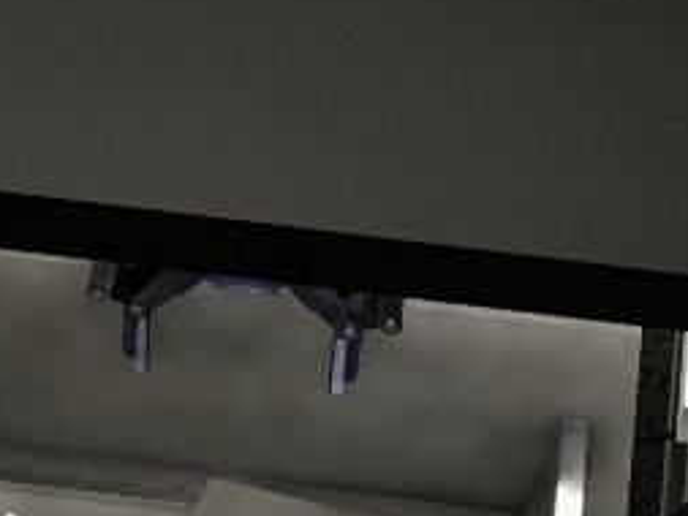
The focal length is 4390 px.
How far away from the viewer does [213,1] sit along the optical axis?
1068 mm

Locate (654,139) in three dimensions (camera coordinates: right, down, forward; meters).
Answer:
(0.074, -0.028, 1.043)

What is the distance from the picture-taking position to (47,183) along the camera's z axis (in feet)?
3.328

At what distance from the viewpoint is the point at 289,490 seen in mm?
2183

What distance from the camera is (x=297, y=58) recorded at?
105.5cm

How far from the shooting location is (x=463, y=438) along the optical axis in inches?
84.95

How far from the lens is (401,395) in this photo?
84.33 inches

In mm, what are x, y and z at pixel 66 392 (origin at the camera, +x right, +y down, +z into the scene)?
(-136, 66, 2162)

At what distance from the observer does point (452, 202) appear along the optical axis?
102.1cm

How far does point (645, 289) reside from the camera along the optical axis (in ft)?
3.322

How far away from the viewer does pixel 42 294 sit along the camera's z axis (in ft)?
6.953
